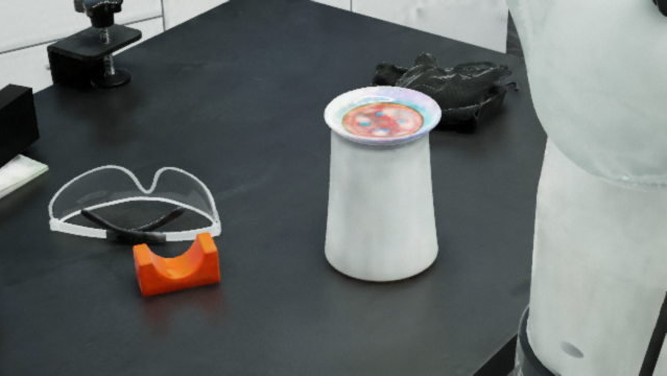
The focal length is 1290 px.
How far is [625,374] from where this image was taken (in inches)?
24.27

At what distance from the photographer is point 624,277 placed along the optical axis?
0.592 m

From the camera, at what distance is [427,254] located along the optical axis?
100.3 centimetres

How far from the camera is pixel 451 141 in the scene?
3.901ft

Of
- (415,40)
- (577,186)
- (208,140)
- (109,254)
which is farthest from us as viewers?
(415,40)

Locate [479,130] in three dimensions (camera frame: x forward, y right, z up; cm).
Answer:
(120.7, 13.7, 5.4)

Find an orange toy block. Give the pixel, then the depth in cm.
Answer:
(155, 275), 98.1 cm

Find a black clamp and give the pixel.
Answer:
(89, 43)

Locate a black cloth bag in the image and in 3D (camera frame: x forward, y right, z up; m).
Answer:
[472,101], at (1.207, 0.130, 0.081)

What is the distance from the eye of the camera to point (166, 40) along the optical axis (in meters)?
1.407

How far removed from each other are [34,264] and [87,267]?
4.3cm

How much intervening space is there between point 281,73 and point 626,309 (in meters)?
0.771

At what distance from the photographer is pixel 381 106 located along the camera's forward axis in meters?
0.998

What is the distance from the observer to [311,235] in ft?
3.469

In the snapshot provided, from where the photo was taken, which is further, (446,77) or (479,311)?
(446,77)

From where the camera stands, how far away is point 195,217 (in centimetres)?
108.7

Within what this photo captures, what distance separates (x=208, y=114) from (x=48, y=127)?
153mm

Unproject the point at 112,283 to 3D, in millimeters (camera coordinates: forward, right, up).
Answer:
(1006, -173, -74)

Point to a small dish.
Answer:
[401, 111]

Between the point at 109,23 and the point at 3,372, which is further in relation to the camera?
the point at 109,23

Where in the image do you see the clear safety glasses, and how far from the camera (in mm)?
(96,192), 1101 mm

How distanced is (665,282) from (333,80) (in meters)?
0.750
